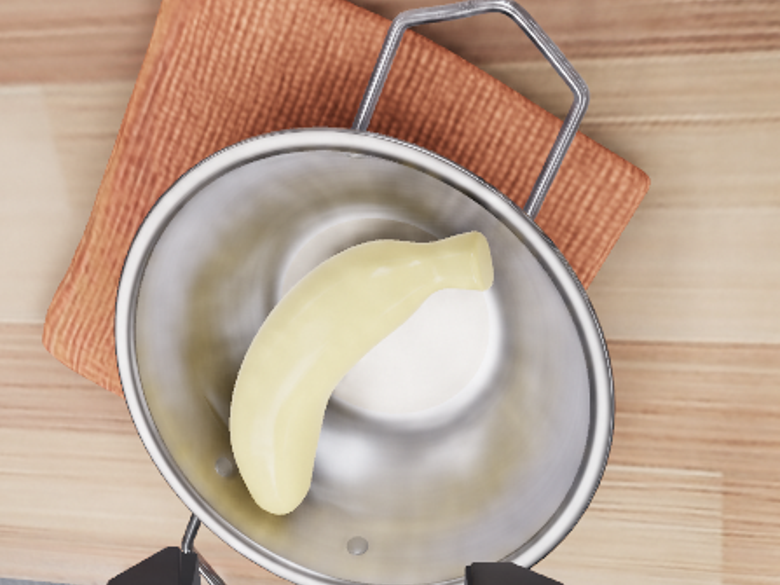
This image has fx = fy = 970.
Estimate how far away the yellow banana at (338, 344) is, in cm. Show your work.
Actual size: about 6.1 cm
Opposite edges: (236, 462), (429, 242)
Apparent size = sqrt((429 - 236)^2 + (462 - 242)^2) = 293 px
Distance from the camera = focal length * actual size / apparent size = 970 * 6.1 / 293 = 20.2 cm
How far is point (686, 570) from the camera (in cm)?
22.1
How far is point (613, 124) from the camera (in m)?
0.192
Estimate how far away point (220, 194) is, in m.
0.192
